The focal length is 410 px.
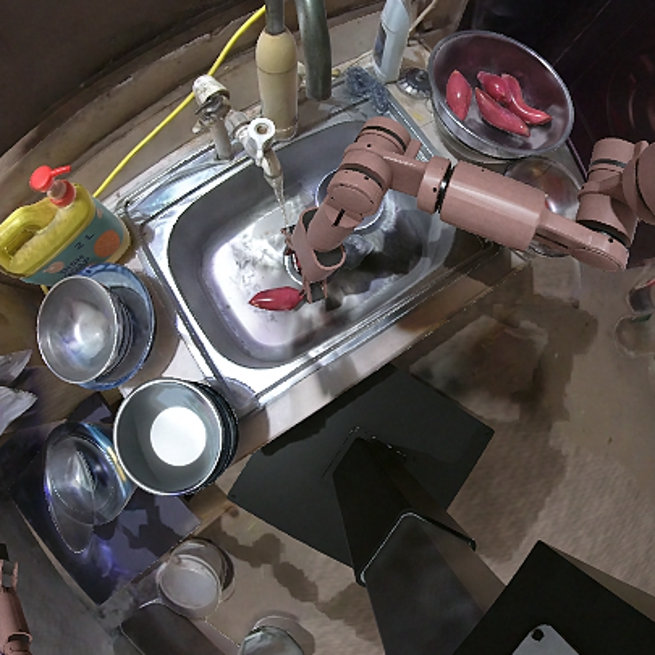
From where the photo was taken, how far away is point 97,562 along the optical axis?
1.02 meters

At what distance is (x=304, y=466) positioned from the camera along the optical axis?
1.08 metres

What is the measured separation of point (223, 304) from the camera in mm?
779

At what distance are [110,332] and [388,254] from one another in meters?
0.53

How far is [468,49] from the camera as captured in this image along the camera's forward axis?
1.861 feet

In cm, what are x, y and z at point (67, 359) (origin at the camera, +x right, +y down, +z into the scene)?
(-37.2, 4.2, 51.0)

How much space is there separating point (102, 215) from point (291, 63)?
32.3cm

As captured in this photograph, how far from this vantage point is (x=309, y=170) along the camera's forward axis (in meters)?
0.77

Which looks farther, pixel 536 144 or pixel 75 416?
pixel 75 416

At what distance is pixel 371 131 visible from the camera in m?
0.40

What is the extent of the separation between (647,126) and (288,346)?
1.50m

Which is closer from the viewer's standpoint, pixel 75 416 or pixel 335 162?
pixel 335 162

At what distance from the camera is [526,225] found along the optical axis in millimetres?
345

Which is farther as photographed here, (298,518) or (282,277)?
(298,518)

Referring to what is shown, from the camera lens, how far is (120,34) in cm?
40.9

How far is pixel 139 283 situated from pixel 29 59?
1.150 ft

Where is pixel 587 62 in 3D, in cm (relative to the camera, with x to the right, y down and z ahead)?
(102.6, -109.2, 120.1)
